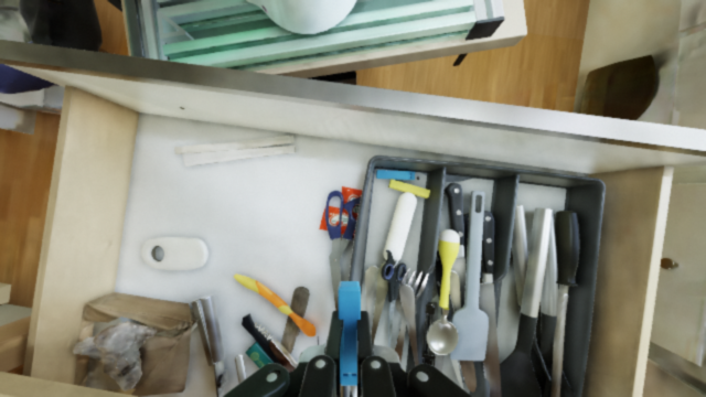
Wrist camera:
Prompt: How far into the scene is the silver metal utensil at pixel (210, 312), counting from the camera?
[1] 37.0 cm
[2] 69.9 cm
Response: 1

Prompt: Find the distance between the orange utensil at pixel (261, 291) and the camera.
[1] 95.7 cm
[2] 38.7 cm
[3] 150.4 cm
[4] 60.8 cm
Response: 2

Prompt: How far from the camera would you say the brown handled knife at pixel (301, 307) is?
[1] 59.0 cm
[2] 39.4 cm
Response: 2

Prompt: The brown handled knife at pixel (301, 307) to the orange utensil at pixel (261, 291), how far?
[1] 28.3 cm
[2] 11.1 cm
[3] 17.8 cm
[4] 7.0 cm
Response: 4

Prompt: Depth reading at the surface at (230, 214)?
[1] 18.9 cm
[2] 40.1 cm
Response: 2

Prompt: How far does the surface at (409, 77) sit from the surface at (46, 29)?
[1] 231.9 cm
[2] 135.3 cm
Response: 2

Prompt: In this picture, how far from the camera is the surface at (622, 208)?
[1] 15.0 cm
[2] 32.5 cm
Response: 2

